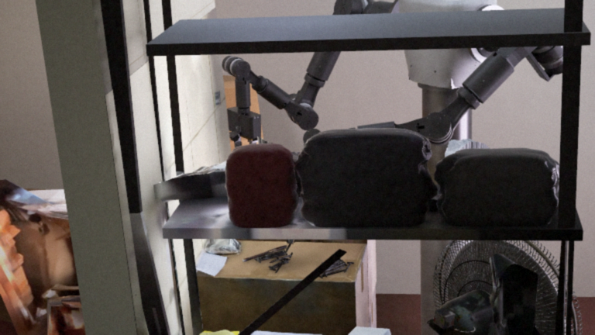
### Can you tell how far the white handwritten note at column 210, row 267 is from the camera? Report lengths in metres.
2.90

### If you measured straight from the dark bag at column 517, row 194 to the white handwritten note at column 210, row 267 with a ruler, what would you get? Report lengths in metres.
1.00

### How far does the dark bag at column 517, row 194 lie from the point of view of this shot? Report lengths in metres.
2.21

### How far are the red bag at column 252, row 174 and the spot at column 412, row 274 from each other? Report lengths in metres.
2.58

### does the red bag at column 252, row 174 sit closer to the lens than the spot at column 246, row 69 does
Yes.

